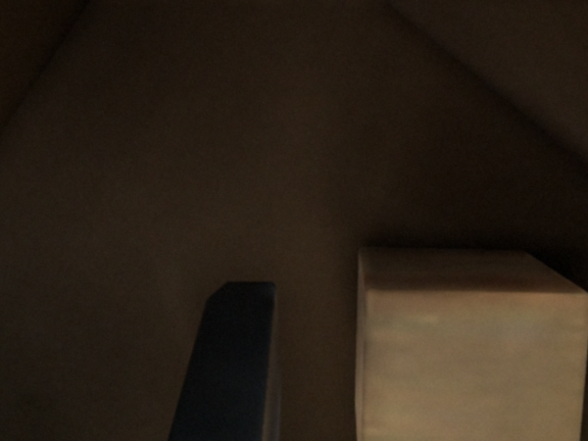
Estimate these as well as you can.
From the end effector fingertips to the surface at (145, 261) it is 2.1 inches.
